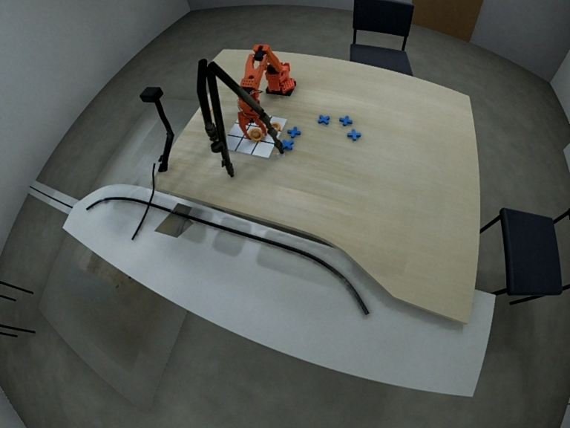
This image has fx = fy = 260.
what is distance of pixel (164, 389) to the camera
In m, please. around 1.146 metres
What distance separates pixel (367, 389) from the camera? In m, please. around 1.073 metres
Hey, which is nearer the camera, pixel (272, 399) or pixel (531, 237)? pixel (531, 237)
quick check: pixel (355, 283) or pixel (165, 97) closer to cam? pixel (355, 283)
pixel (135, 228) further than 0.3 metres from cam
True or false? true
